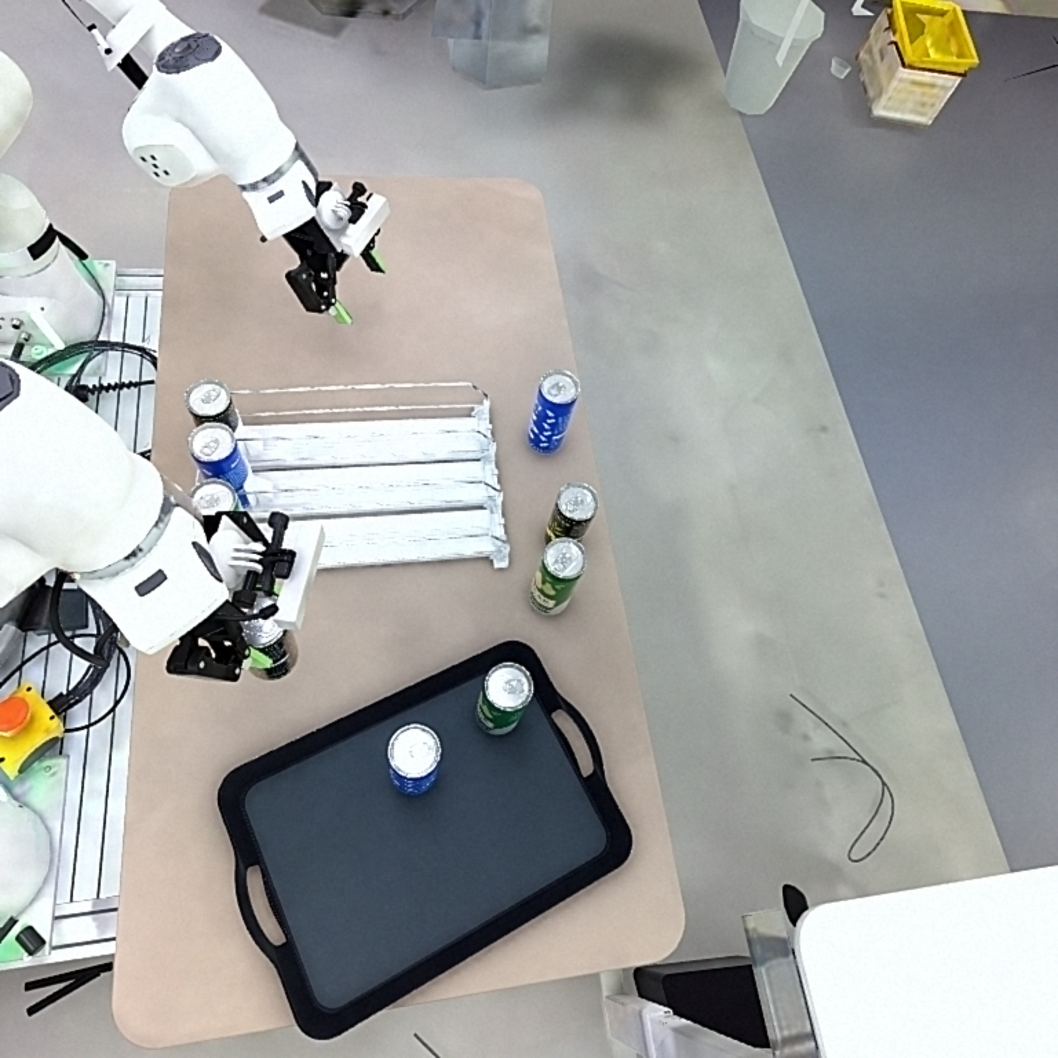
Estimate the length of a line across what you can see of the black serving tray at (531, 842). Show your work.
Actual size: about 28.9 cm
Opposite edges: (357, 711), (482, 949)
Size in pixels = sqrt((482 - 357)^2 + (949 - 711)^2) = 269 px
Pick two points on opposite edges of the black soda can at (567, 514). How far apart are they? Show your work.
Actual size: about 5.1 cm
Opposite edges: (552, 509), (590, 523)
Size in pixels = sqrt((590 - 552)^2 + (523 - 509)^2) = 40 px
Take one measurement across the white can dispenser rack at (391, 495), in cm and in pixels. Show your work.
Actual size: about 32.8 cm
Opposite edges: (245, 482), (497, 474)
Size in pixels = sqrt((497 - 245)^2 + (482 - 474)^2) = 252 px
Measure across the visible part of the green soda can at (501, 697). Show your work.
Actual size: about 5.1 cm
Opposite edges: (482, 688), (524, 709)
Size in pixels = sqrt((524 - 482)^2 + (709 - 688)^2) = 47 px
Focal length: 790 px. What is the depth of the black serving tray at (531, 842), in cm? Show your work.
Depth = focal length * actual size / size in pixels = 790 * 28.9 / 269 = 84.9 cm
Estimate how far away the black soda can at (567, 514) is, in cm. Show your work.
Depth = focal length * actual size / size in pixels = 790 * 5.1 / 40 = 100.7 cm
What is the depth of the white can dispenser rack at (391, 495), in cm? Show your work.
Depth = focal length * actual size / size in pixels = 790 * 32.8 / 252 = 102.8 cm
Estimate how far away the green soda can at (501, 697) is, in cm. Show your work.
Depth = focal length * actual size / size in pixels = 790 * 5.1 / 47 = 85.7 cm
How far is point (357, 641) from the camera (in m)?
0.977
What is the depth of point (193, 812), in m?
0.870
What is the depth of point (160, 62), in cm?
80.3
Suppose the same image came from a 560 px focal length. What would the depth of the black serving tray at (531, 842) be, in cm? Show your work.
Depth = focal length * actual size / size in pixels = 560 * 28.9 / 269 = 60.2 cm
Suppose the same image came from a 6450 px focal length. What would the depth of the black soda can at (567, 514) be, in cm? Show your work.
Depth = focal length * actual size / size in pixels = 6450 * 5.1 / 40 = 822.4 cm
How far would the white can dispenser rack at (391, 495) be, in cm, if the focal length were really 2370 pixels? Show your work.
Depth = focal length * actual size / size in pixels = 2370 * 32.8 / 252 = 308.5 cm
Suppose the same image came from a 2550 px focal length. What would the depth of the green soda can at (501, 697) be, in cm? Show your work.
Depth = focal length * actual size / size in pixels = 2550 * 5.1 / 47 = 276.7 cm
